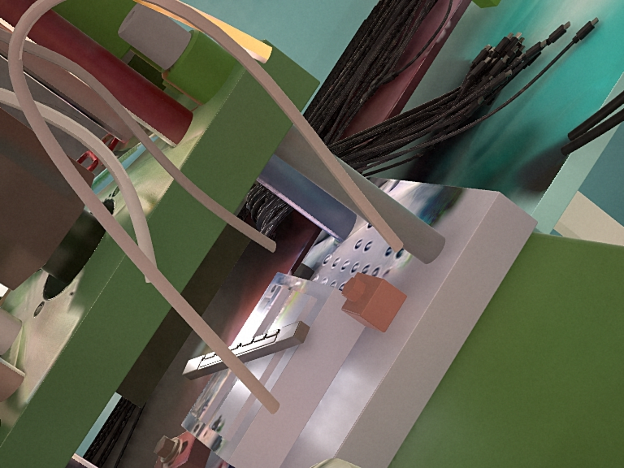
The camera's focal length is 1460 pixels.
<question>Which sits in front relative to the camera, the surface at (x=117, y=174) or the surface at (x=424, y=133)?</question>
<answer>surface at (x=117, y=174)</answer>
<question>Where along the depth axis is the surface at (x=61, y=53), counting from the camera, in m? Leave out the unit.</question>
<answer>1.20</answer>
<question>does the grey bar located at (x=257, y=346) sit further than 3 meters away from the lens
Answer yes or no.</question>
<answer>no</answer>
<question>Looking at this photo, what's the depth of the surface at (x=96, y=12), in m? Leave out the unit.</question>
<answer>1.27</answer>
<question>What distance separates the surface at (x=62, y=240) from the camera, in m? Leave out the unit.</question>
<answer>1.29</answer>
<question>From the camera, how far is the surface at (x=14, y=299), in m? Leave out the unit.</question>
<answer>1.41</answer>
